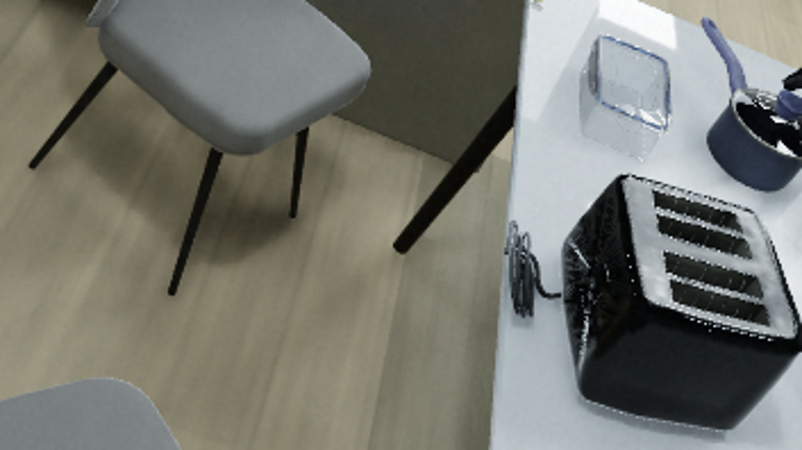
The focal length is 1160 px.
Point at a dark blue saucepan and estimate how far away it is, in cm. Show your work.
Location: (741, 167)
Edge pixels: (713, 123), (785, 184)
Apparent size = √((785 - 713)² + (184 - 123)²) = 94 px
Physical size ≈ 15.1 cm
Distance = focal length · physical size / apparent size = 1160 · 15.1 / 94 = 186.3 cm
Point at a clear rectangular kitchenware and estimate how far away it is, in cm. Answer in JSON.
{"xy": [621, 62], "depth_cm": 183.8}
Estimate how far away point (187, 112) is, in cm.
197.3
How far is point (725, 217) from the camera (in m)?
1.500
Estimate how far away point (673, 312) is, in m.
1.310
